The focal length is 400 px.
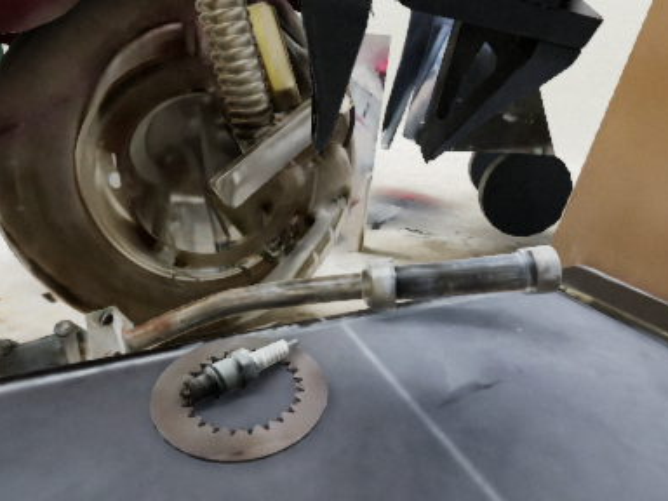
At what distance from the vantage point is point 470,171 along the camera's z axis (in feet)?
5.406

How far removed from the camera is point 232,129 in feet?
1.439

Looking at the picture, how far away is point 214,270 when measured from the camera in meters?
0.539

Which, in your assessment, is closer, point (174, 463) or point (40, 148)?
point (174, 463)

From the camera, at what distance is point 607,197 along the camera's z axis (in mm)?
446

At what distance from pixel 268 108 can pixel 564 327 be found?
35.9 centimetres

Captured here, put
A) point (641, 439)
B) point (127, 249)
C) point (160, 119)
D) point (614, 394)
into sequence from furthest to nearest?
point (127, 249), point (160, 119), point (614, 394), point (641, 439)

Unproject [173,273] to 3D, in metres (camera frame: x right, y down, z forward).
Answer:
(-0.197, 0.029, 0.504)

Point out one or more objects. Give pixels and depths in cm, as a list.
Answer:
- clutch plate (300, 414): 21.8 cm
- dark flat slab (639, 313): 35.9 cm
- spark plug (228, 369): 22.5 cm

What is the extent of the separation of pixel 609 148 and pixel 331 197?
0.347m

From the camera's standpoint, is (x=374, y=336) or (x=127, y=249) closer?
(x=374, y=336)

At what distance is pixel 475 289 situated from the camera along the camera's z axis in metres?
0.304

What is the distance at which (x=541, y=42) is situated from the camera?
0.409 feet

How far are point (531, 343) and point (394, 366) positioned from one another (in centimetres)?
12.6

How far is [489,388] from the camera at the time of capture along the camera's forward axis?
25.7cm

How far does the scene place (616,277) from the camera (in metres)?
0.442

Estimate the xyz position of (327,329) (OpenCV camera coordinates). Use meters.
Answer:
(-0.004, 0.060, 0.299)

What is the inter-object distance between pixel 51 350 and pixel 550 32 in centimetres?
40.2
